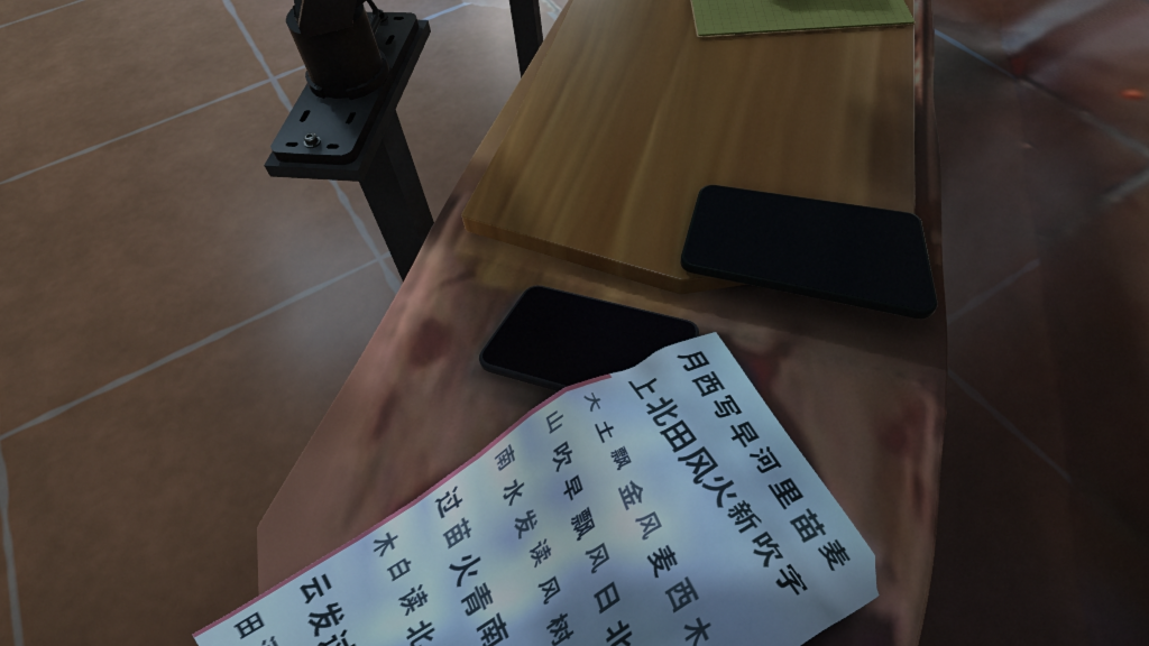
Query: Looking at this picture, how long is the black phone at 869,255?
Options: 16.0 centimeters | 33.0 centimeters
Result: 16.0 centimeters
